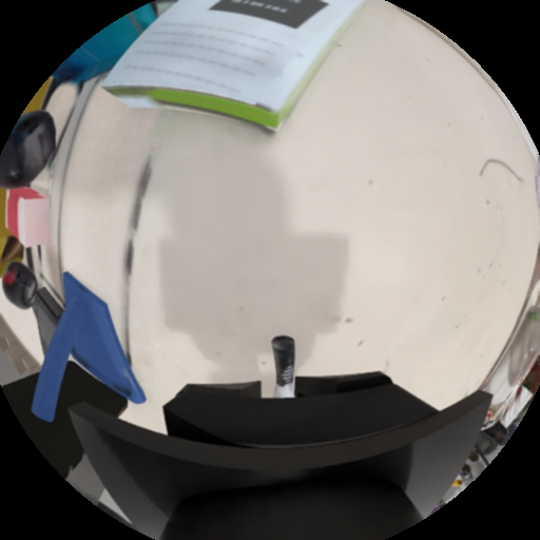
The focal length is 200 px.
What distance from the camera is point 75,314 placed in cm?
9.7

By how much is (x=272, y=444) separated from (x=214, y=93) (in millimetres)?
120

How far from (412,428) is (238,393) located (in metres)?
0.046

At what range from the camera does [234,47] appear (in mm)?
54

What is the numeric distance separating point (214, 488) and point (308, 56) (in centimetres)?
15.2

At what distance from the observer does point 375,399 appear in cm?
4.2

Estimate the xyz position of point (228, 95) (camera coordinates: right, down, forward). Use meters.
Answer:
(-0.018, -0.075, 0.063)

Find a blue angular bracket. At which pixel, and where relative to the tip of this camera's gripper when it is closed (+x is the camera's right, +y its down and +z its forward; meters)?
(103,348), offset (-0.141, -0.013, 0.000)

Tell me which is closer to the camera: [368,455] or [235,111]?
[368,455]

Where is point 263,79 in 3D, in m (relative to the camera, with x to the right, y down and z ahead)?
(-0.003, -0.085, 0.062)

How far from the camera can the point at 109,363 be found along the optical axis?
121mm

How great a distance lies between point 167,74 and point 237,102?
42mm

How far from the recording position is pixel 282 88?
6.4 cm

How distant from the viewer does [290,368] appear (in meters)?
0.110

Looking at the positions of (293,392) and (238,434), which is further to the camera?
(293,392)

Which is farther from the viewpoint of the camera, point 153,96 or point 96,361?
point 96,361

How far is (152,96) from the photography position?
6.6cm

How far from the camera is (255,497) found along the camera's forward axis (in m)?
0.017
